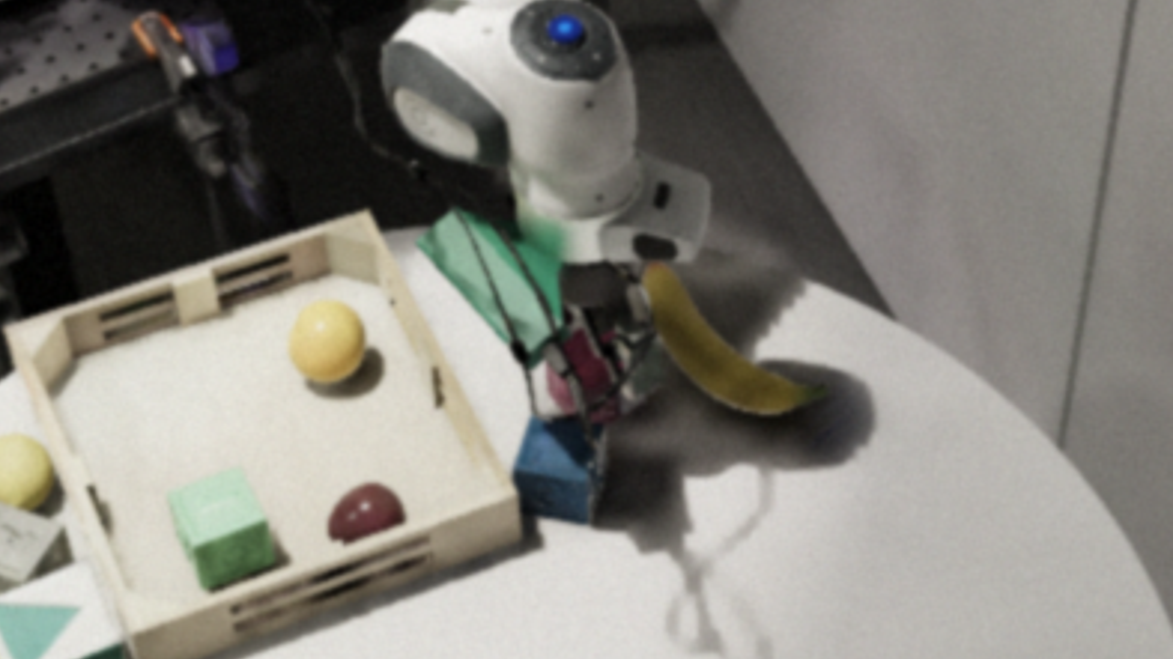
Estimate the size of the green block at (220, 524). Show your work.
Real span ≈ 7.2 cm
Endpoints: (203, 479), (240, 575)
Span in pixels = √((240 - 203)² + (575 - 479)²) = 103 px
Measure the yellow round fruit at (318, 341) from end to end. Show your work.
Real span ≈ 5.8 cm
Endpoints: (286, 341), (367, 341)
Span in pixels = 367 - 286 = 81 px
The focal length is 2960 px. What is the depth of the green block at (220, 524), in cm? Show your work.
Distance from the camera = focal length × real span / span in pixels = 2960 × 7.2 / 103 = 206.9 cm
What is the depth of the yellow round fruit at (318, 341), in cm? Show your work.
Distance from the camera = focal length × real span / span in pixels = 2960 × 5.8 / 81 = 212.0 cm
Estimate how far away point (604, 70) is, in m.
1.897
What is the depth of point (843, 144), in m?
3.201
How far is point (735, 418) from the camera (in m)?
2.184
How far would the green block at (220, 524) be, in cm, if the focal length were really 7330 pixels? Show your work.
Distance from the camera = focal length × real span / span in pixels = 7330 × 7.2 / 103 = 512.4 cm
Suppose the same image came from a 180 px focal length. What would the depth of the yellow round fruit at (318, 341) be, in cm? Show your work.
Distance from the camera = focal length × real span / span in pixels = 180 × 5.8 / 81 = 12.9 cm
